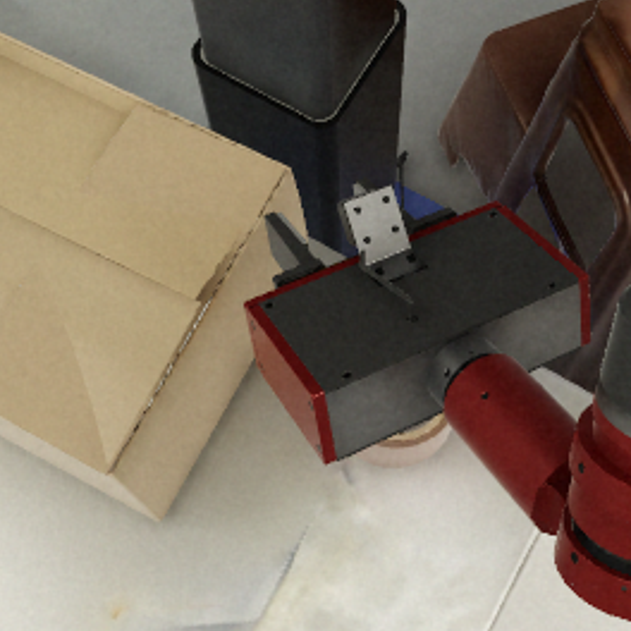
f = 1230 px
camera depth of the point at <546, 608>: 970 mm.
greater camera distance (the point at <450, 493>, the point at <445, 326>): The point at <450, 493>.
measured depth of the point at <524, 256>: 611 mm.
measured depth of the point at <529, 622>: 968 mm.
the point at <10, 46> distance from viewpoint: 904 mm.
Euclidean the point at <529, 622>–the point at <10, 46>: 583 mm.
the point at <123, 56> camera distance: 2076 mm.
